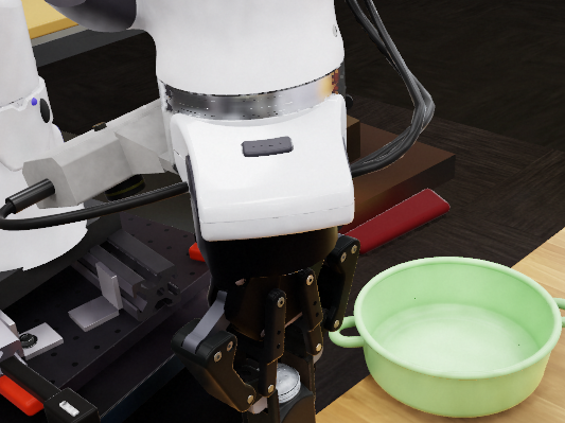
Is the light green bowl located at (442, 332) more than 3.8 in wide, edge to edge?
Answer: Yes
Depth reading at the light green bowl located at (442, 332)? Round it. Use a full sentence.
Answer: The depth of the light green bowl located at (442, 332) is 27 in.
